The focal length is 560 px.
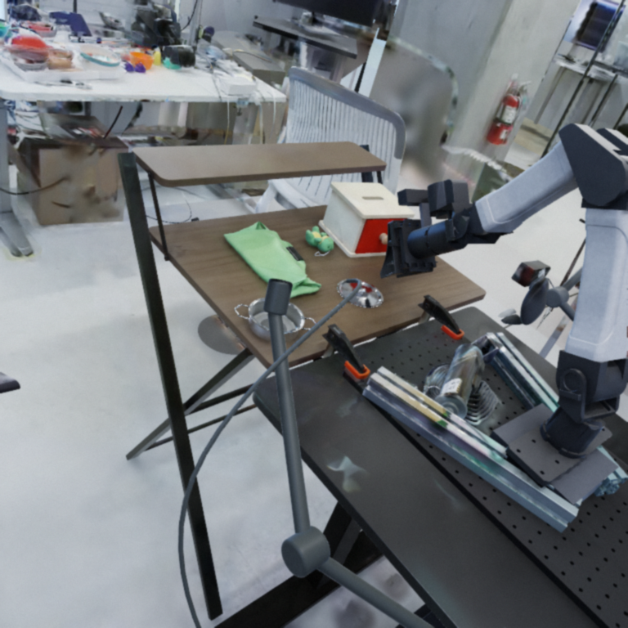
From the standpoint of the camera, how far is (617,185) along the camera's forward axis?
0.67 m

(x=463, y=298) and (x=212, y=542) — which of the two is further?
(x=212, y=542)

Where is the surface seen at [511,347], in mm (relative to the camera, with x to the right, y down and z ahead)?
(360, 62, 1021)

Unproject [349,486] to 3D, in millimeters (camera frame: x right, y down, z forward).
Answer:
(47, 227, 739)

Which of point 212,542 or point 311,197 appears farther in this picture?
point 311,197

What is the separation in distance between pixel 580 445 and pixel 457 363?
8.89 inches

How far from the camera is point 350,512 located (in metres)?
0.72

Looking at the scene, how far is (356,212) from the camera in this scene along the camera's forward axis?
1.21 meters

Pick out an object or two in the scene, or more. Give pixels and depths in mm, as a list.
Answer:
- metallic grey cylinder (471, 367): 925 mm
- green cloth (268, 255): 1136 mm
- green doll (320, 242): 1227 mm

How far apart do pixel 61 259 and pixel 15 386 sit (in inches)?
66.70

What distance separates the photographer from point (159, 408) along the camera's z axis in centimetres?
168.7

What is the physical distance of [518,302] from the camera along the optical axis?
113.09 inches

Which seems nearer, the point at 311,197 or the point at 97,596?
the point at 97,596

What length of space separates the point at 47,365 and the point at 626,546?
156.0cm

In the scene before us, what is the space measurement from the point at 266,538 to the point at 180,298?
101.8 centimetres

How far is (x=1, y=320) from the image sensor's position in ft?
5.90

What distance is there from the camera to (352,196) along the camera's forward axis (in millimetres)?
1248

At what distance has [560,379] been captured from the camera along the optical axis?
30.13 inches
